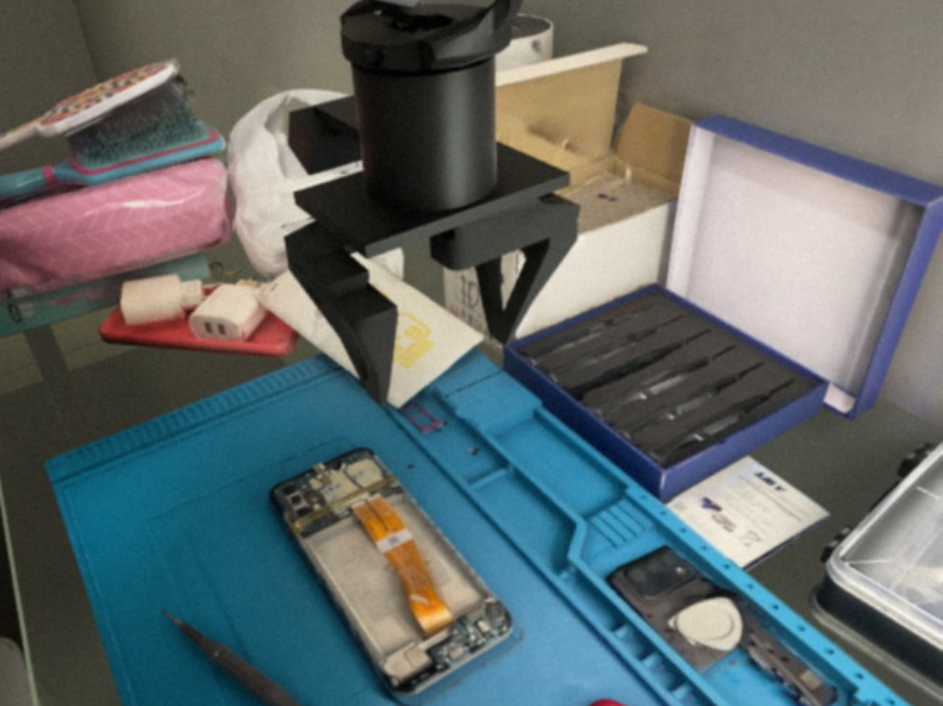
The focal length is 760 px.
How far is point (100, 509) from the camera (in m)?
0.481
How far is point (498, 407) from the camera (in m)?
0.521
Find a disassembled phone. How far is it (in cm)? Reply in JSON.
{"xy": [410, 640], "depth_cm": 38.9}
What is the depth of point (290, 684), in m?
0.376
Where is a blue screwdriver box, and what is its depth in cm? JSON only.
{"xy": [691, 348], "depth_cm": 54.9}
